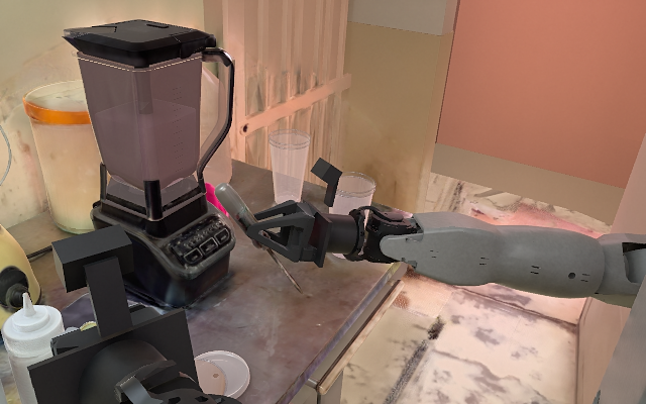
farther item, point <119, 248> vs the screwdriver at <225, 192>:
The screwdriver at <225, 192>.
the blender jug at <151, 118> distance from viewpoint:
79.8 centimeters.
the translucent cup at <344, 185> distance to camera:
109.5 centimeters.
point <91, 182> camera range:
106.1 centimeters.
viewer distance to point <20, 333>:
57.6 centimeters.
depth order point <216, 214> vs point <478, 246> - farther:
Point <216, 214>.
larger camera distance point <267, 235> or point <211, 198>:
Point <211, 198>.
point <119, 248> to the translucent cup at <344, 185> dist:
77.8 centimeters.
